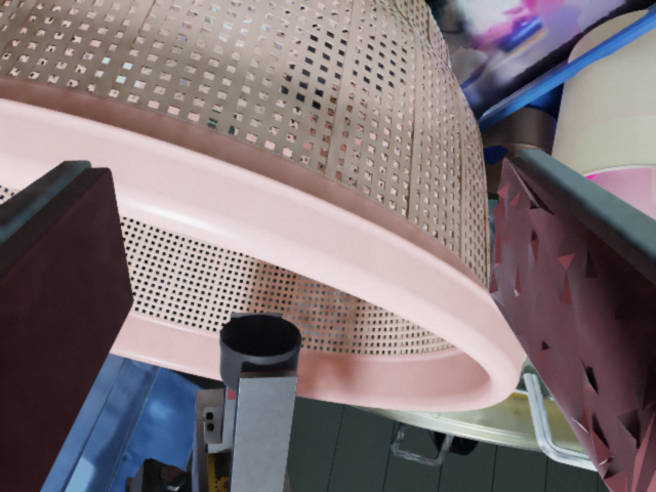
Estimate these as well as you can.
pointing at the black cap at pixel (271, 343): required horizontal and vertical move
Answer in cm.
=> left 1.5; down 11.3
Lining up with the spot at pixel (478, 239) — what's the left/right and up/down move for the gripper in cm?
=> right 7.9; down 7.5
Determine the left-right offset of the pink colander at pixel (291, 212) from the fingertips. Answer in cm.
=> left 0.4
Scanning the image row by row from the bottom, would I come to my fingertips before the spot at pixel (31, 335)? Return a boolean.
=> false
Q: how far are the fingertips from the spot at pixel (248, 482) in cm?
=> 18.7
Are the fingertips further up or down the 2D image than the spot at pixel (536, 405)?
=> up
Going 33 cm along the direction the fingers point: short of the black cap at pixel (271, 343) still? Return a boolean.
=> false
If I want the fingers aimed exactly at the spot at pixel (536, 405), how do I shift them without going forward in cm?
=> right 16.6; down 24.8
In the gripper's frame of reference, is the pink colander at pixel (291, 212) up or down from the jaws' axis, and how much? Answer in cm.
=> down 2.8
